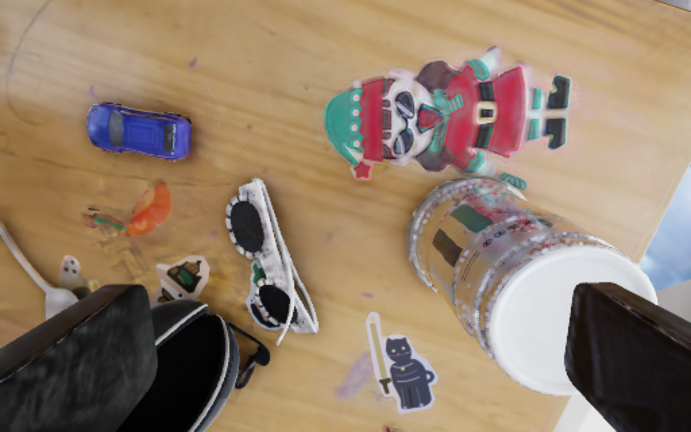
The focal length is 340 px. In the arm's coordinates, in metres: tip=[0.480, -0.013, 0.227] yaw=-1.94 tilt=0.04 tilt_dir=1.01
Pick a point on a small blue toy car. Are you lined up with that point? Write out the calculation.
Small blue toy car: pixel (126, 132)
Spot straight below the gripper: (358, 196)
Offset right in the picture: about -0.152 m
Offset up in the picture: about 0.044 m
Picture right, in the arm's axes = (cos(yaw), sin(yaw)) = (cos(-1.94), sin(-1.94)) = (-0.361, -0.933)
Picture up, in the arm's axes = (-sin(yaw), cos(yaw)) = (0.933, -0.361)
Move = offset right * picture right + offset up * picture up = -0.152 * (-0.361, -0.933) + 0.044 * (0.933, -0.361) = (0.096, 0.126) m
New position = tip + move = (0.480, -0.013) + (0.096, 0.126) = (0.576, 0.113) m
Length of the move = sqrt(0.096^2 + 0.126^2) = 0.158 m
Lined up (within 0.02 m)? 0.158 >= 0.02, so no
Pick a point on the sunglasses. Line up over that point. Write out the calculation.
Sunglasses: pixel (247, 234)
Spot straight below the gripper: (358, 196)
Offset right in the picture: about -0.078 m
Offset up in the picture: about -0.026 m
Picture right, in the arm's axes = (cos(yaw), sin(yaw)) = (cos(-1.94), sin(-1.94)) = (-0.361, -0.933)
Picture up, in the arm's axes = (-sin(yaw), cos(yaw)) = (0.933, -0.361)
Move = offset right * picture right + offset up * picture up = -0.078 * (-0.361, -0.933) + (-0.026) * (0.933, -0.361) = (0.004, 0.082) m
New position = tip + move = (0.480, -0.013) + (0.004, 0.082) = (0.484, 0.069) m
Length of the move = sqrt(0.004^2 + 0.082^2) = 0.082 m
Lined up already (within 0.02 m)? 0.082 >= 0.02, so no
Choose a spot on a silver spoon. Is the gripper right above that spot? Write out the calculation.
Silver spoon: pixel (54, 299)
Spot straight below the gripper: (358, 196)
Offset right in the picture: about -0.243 m
Offset up in the picture: about -0.084 m
Picture right, in the arm's axes = (cos(yaw), sin(yaw)) = (cos(-1.94), sin(-1.94)) = (-0.361, -0.933)
Picture up, in the arm's axes = (-sin(yaw), cos(yaw)) = (0.933, -0.361)
Move = offset right * picture right + offset up * picture up = -0.243 * (-0.361, -0.933) + (-0.084) * (0.933, -0.361) = (0.009, 0.257) m
New position = tip + move = (0.480, -0.013) + (0.009, 0.257) = (0.489, 0.244) m
Length of the move = sqrt(0.009^2 + 0.257^2) = 0.257 m
Lined up (within 0.02 m)? 0.257 >= 0.02, so no
